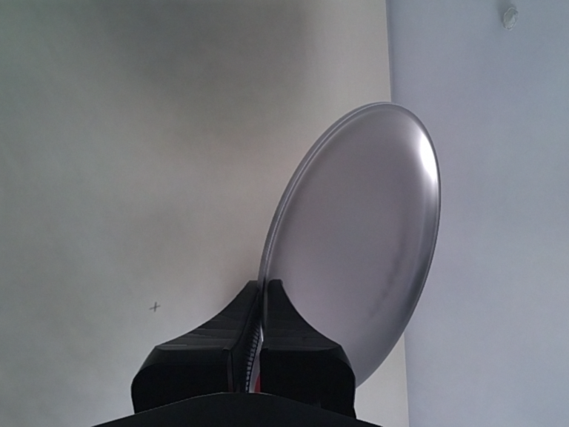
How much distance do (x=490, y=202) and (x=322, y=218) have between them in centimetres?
30.0

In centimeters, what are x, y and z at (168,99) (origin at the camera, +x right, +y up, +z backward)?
(-8.6, 8.4, -21.2)

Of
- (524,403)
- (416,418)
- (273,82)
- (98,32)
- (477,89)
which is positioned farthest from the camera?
(416,418)

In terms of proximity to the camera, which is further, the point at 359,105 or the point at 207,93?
the point at 359,105

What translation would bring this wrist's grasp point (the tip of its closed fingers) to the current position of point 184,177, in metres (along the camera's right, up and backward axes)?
(-0.071, 0.073, -0.087)

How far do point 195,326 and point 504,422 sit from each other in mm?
564

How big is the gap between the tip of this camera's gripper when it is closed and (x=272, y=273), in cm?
1.4

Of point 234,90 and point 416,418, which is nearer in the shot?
point 234,90

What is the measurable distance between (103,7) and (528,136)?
0.395m

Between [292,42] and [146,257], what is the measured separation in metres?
0.234

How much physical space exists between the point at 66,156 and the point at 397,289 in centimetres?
27.2

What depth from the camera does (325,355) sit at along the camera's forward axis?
7.0 cm

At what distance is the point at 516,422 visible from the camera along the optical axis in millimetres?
466

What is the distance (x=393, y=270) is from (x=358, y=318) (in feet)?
0.182

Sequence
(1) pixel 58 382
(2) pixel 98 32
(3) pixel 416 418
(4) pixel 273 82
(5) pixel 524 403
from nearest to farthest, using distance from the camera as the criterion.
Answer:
(2) pixel 98 32 < (1) pixel 58 382 < (4) pixel 273 82 < (5) pixel 524 403 < (3) pixel 416 418

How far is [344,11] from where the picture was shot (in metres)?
0.308

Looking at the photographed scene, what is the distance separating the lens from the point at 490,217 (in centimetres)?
36.5

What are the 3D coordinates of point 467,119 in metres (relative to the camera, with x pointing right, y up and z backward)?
(0.217, 0.111, -0.338)

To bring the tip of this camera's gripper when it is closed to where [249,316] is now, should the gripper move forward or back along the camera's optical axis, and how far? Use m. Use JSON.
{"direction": "back", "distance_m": 0.037}

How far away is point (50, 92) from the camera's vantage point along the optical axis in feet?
0.555

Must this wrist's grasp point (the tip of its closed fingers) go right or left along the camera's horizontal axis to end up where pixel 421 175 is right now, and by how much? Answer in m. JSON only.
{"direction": "right", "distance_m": 0.122}

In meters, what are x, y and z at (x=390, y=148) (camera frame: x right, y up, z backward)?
(0.076, 0.046, -0.203)

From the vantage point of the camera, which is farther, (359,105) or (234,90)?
(359,105)

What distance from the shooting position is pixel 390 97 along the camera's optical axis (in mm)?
393

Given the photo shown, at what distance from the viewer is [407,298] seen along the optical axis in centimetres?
25.9

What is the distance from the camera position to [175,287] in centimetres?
24.2

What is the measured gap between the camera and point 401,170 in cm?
22.1
